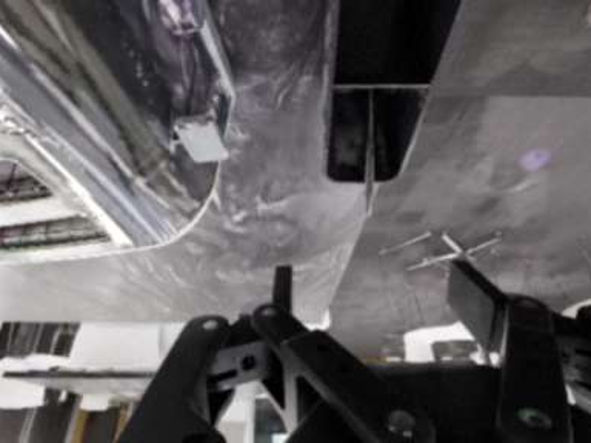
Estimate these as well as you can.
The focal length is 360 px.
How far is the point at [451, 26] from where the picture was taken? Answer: The point at [451, 26] sits about 179 millimetres away.
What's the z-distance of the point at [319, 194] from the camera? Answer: Roughly 502 millimetres.
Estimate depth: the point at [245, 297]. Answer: Roughly 881 millimetres from the viewpoint.
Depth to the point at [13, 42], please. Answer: The camera is 131 millimetres from the point at [13, 42].
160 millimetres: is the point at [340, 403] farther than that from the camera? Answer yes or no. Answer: no
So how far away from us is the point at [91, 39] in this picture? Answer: I'd say 153 millimetres.
